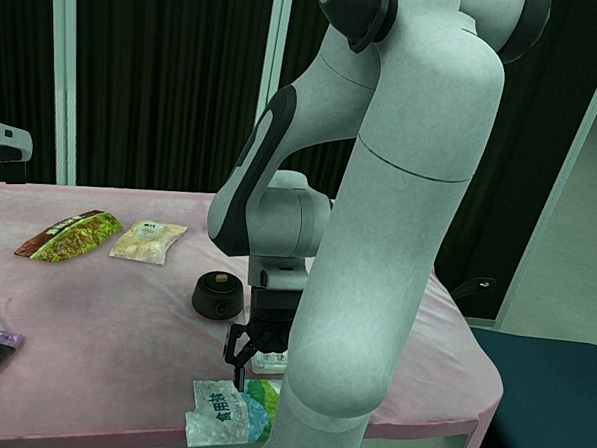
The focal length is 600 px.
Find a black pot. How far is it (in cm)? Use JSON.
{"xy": [223, 306], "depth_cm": 104.7}
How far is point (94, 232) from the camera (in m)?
1.214
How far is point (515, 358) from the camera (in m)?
1.813
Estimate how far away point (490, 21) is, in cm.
51.8
